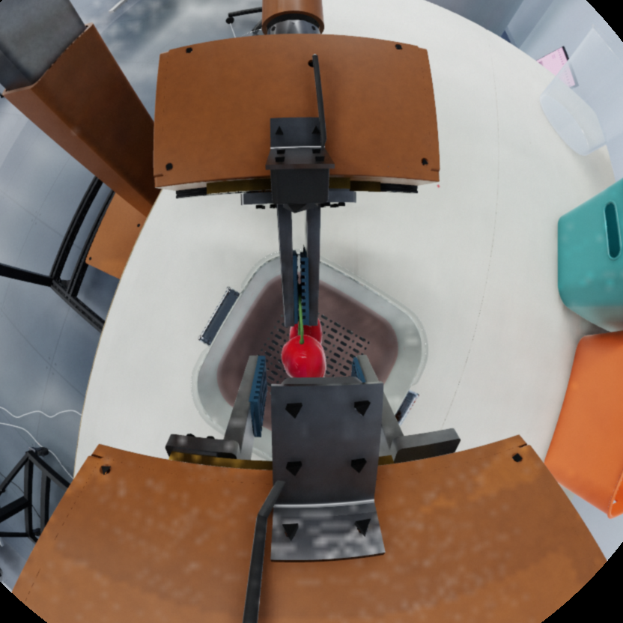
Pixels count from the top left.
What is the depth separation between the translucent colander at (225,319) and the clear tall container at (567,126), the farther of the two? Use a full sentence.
The additional distance from the camera to the clear tall container at (567,126), beyond the translucent colander at (225,319), is 9.4 cm.

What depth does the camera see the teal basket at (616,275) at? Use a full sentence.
The distance from the camera to the teal basket at (616,275) is 18.9 cm.

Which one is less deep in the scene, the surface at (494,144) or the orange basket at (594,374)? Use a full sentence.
Weighing the surface at (494,144) against the orange basket at (594,374) for camera distance, the nearer is the orange basket at (594,374).

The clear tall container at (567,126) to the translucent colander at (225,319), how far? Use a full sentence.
The translucent colander at (225,319) lies at a distance from the clear tall container at (567,126) of about 65.3 cm.

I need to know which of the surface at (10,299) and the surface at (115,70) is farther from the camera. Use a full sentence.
Measured from the camera, the farther of the surface at (10,299) and the surface at (115,70) is the surface at (10,299).

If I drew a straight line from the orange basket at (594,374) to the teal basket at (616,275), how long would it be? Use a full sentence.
The actual distance between the orange basket at (594,374) and the teal basket at (616,275) is close to 14.0 cm.

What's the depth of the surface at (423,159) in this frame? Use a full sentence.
The surface at (423,159) is at a depth of 13.0 cm.

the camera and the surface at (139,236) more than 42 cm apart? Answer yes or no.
no

